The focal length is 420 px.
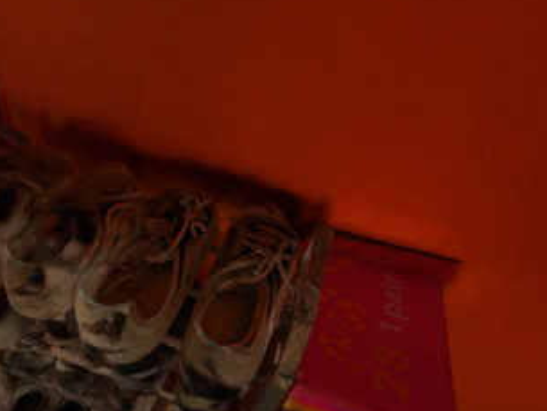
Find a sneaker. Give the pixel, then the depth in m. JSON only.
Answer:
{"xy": [260, 241], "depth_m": 0.503}

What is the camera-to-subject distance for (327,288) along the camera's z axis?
575mm

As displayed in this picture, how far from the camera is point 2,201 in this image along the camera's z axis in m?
0.43

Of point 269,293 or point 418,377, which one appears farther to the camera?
point 418,377

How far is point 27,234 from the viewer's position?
16.61 inches

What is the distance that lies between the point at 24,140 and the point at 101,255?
28.1cm

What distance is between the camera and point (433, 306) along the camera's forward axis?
596 mm

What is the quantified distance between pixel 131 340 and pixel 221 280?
4.68 inches

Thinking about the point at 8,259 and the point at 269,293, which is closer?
the point at 8,259

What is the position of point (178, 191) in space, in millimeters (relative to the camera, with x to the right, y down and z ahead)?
(-131, -18, 562)

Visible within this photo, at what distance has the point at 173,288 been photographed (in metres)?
0.46

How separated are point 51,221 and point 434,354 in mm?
486

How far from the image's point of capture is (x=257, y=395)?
58.4 cm

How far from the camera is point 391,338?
537 millimetres

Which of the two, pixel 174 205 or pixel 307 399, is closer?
pixel 307 399

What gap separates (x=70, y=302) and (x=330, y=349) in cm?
30.7

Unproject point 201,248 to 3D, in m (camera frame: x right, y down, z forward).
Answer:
(-0.094, 0.056, 0.529)

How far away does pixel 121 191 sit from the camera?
53.4 cm
